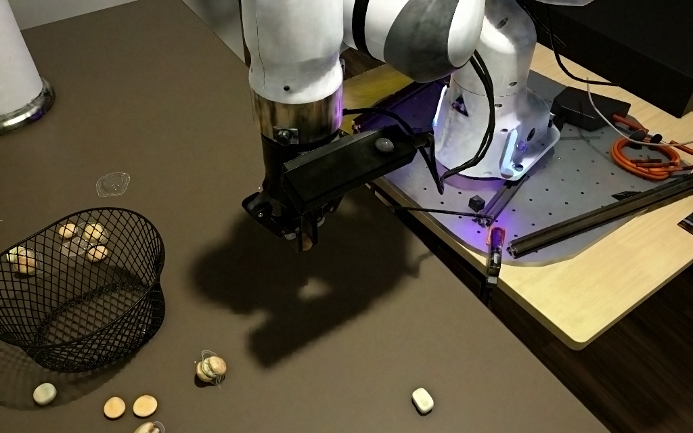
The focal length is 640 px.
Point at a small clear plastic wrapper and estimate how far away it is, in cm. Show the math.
Position in the image: (110, 185)
Edge pixels: (96, 185), (128, 183)
Size in pixels = √((128 − 96)² + (185 − 183)²) = 32 px
Real size ≈ 4.7 cm
Depth = focal length × real size / size in pixels = 640 × 4.7 / 32 = 94.0 cm
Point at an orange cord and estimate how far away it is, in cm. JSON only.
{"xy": [666, 172], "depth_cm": 104.5}
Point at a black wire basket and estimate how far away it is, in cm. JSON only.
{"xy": [37, 350], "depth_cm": 65.1}
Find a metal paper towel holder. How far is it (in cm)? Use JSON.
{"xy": [13, 124], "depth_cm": 102.5}
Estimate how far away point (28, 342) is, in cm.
73.5
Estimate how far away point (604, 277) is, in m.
0.92
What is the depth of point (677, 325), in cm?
189.2
